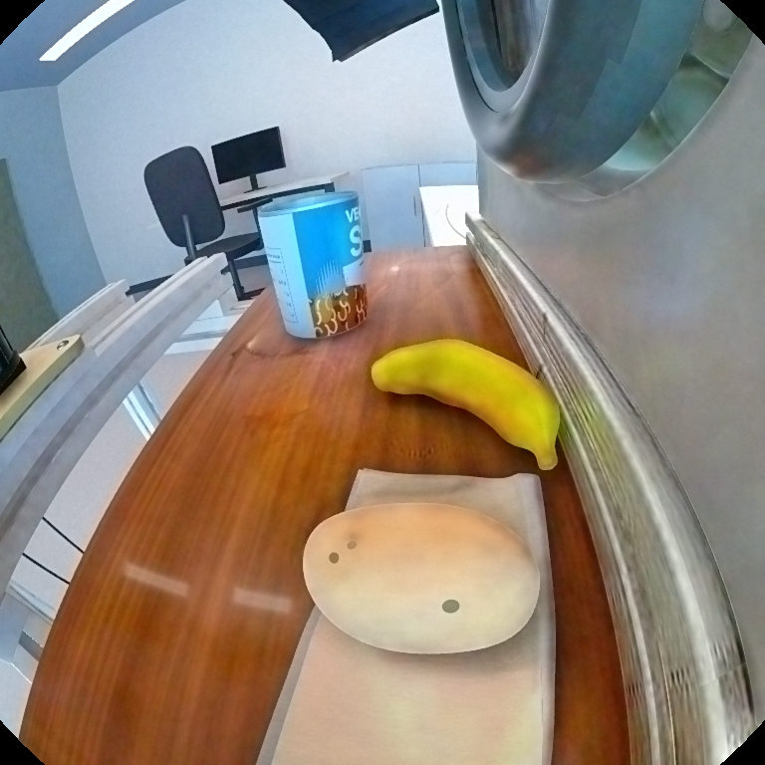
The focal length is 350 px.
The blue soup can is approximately 5.8 centimeters in width.
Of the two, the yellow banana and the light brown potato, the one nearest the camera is the light brown potato.
